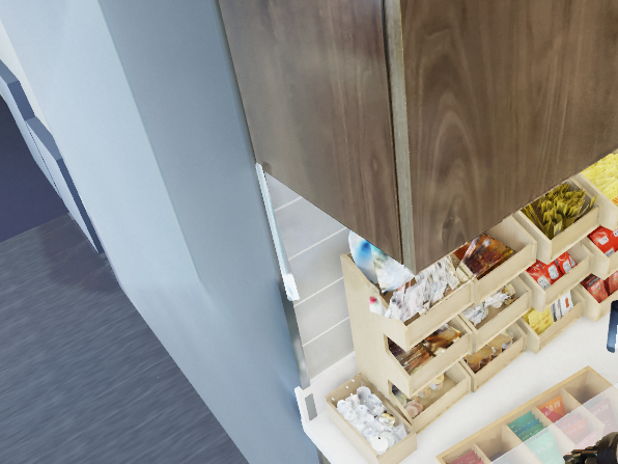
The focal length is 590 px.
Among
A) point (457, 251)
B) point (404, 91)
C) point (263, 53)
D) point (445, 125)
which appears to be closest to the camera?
point (404, 91)

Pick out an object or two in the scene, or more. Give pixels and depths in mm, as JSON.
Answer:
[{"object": "wooden rack", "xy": [587, 222], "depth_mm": 1162}, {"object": "wooden box", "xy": [402, 445], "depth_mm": 1111}, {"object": "wooden condiment organizer", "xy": [368, 322], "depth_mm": 1086}]

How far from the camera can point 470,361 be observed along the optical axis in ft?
4.10

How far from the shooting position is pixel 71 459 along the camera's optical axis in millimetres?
2290

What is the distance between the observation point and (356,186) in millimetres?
668

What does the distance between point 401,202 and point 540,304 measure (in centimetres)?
71.9

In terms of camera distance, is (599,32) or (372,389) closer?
(599,32)

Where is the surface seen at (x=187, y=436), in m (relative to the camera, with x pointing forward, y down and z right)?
(2.293, 0.787, -0.469)

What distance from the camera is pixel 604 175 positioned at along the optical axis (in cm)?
120.8

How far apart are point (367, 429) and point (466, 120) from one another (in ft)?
2.41

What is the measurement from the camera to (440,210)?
624mm

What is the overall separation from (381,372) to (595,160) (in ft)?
1.88

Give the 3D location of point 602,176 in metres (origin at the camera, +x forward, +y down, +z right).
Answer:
(1.208, -0.112, 0.597)

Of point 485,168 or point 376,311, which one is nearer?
point 485,168

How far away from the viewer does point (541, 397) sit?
1.09 m

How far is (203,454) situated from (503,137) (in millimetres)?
1933

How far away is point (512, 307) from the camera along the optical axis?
117.4 centimetres

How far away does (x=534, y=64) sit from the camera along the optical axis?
24.01 inches
